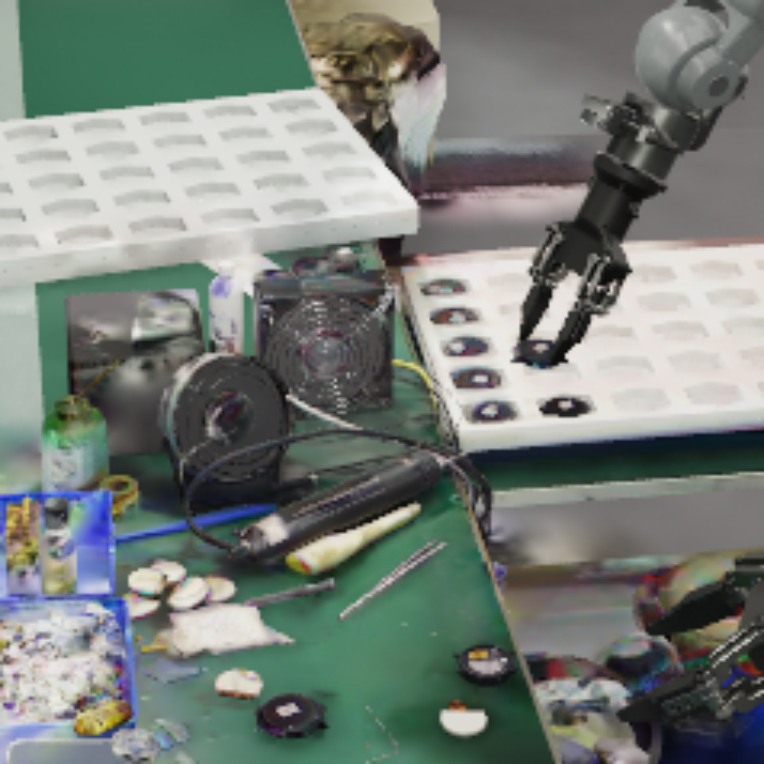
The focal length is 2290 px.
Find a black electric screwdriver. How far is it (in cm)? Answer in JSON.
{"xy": [348, 505], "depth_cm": 191.0}
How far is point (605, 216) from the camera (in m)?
2.12
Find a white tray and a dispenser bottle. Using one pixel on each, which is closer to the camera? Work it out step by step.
White tray: pixel (743, 373), depth ≈ 234.5 cm
Dispenser bottle: pixel (85, 457), depth ≈ 192.0 cm
Compare the depths: 192.0 < 234.5
Closer: dispenser bottle
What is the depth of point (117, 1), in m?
3.01
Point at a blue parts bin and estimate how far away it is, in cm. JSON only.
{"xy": [107, 717], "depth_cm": 161.1}
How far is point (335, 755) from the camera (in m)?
1.67
